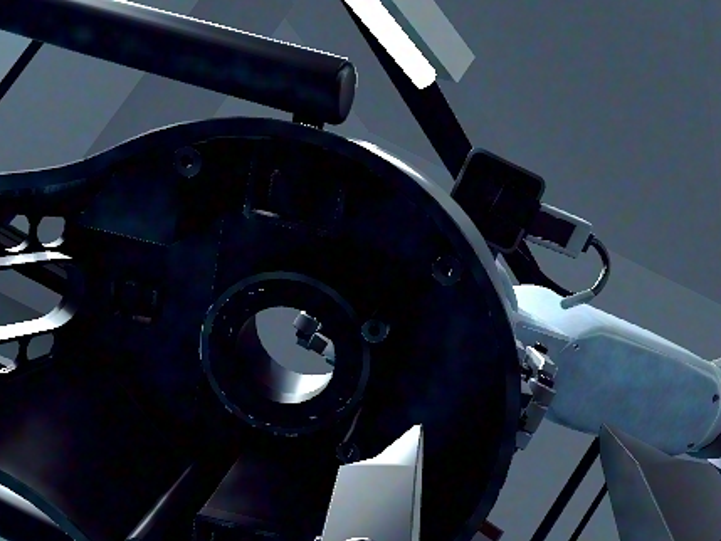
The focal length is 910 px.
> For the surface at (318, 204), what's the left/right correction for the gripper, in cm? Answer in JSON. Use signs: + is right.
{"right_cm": -4.0}
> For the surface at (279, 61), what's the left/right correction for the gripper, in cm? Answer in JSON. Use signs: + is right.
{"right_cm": -4.7}
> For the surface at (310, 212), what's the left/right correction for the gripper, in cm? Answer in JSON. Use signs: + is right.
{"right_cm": -4.2}
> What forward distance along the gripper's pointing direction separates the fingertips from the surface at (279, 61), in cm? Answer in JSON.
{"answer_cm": 3.2}
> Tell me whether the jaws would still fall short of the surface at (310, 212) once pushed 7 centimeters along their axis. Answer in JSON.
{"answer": false}
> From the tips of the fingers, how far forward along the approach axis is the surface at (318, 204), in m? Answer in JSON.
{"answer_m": 0.032}
